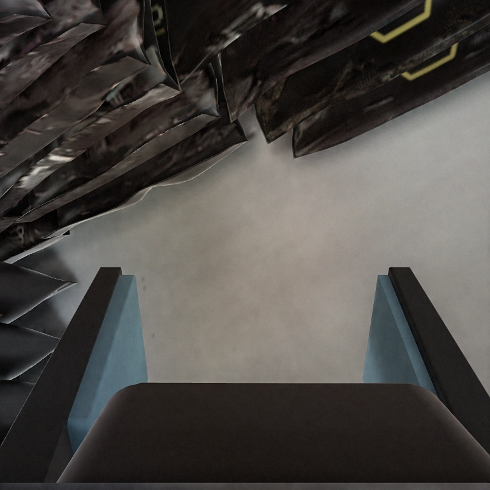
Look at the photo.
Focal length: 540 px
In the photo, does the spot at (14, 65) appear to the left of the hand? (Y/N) Y
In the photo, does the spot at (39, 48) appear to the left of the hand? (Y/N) Y
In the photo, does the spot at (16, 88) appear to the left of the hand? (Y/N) Y
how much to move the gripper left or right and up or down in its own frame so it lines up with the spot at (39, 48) 6.5 centimeters to the left, then 4.1 centimeters up
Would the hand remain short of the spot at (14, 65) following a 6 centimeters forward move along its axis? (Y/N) Y
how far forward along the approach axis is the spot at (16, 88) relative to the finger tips 9.4 centimeters
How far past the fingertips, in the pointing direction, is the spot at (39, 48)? 8.5 centimeters
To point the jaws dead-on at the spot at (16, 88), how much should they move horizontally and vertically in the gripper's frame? 7.9 centimeters to the left, then 2.7 centimeters up
